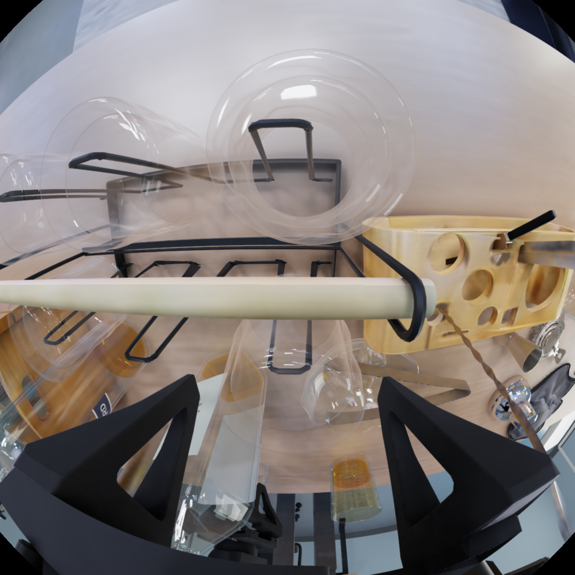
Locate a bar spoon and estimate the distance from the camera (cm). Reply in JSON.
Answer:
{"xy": [513, 404], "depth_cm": 8.6}

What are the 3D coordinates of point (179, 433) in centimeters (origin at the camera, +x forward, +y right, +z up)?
(8.5, -4.2, -5.7)

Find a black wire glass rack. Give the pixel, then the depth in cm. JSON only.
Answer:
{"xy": [145, 293], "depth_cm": 7.3}

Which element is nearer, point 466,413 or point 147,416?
point 147,416

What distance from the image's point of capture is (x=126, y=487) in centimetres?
22.2

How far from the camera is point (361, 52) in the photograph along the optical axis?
0.171 m

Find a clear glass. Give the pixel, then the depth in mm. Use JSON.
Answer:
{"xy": [299, 409], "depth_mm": 98}

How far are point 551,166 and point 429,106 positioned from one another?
0.685ft

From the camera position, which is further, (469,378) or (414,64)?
(469,378)

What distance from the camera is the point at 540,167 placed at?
19.0 cm

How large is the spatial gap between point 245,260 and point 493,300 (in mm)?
237

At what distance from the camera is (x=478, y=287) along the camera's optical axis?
0.241 m

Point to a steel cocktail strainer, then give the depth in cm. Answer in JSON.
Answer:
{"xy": [552, 342], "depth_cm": 25.3}

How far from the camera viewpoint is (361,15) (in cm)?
15.2

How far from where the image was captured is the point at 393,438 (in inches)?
3.24

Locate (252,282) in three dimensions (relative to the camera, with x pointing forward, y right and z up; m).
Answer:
(0.074, -0.010, 0.001)

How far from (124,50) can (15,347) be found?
0.351 metres

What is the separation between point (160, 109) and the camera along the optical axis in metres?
0.197

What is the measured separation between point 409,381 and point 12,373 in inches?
16.37

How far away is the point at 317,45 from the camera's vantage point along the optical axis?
0.171 metres

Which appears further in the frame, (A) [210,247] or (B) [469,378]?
(B) [469,378]
